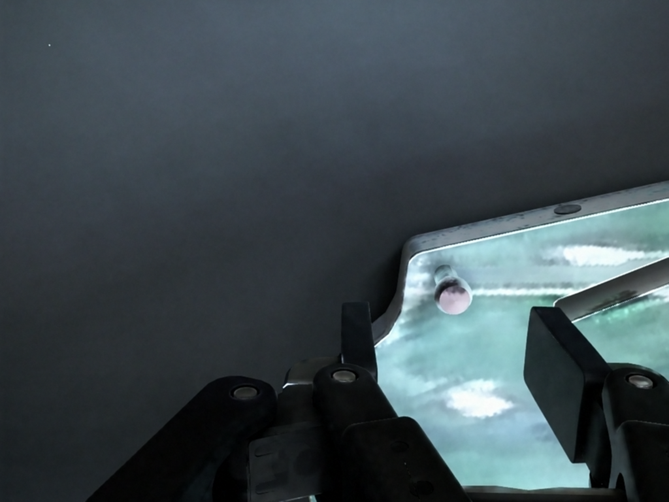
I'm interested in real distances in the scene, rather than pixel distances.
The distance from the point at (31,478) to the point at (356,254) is 0.174 m.
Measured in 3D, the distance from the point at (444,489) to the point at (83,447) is 0.234 m.
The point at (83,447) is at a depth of 0.282 m.
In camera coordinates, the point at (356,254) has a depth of 0.252 m.
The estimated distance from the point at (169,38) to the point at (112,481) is 0.174 m.
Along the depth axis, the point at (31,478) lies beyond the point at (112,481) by 0.192 m.
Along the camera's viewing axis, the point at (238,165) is 0.243 m out.
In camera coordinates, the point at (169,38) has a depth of 0.230 m.
